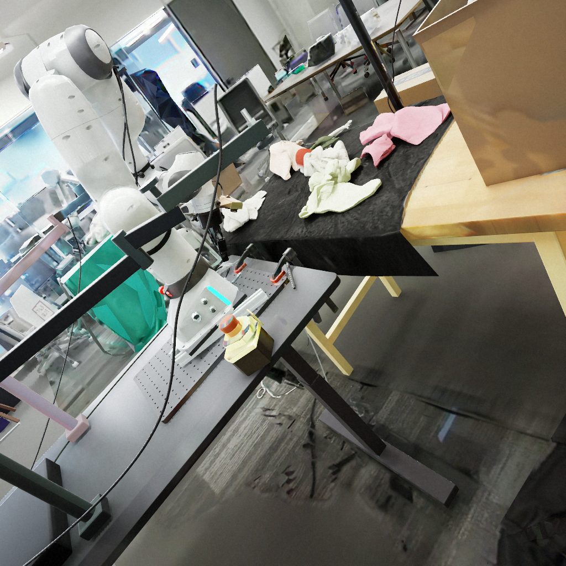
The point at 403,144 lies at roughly 46.0 in from the camera.
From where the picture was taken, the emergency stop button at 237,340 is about 33.9 in away.
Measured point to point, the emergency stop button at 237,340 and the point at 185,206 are 23.6 in apart.
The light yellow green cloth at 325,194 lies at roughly 45.9 in from the camera.
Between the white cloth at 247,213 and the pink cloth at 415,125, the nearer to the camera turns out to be the pink cloth.
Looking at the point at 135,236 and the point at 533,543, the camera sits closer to the point at 135,236.
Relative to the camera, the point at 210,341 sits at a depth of 41.4 in.
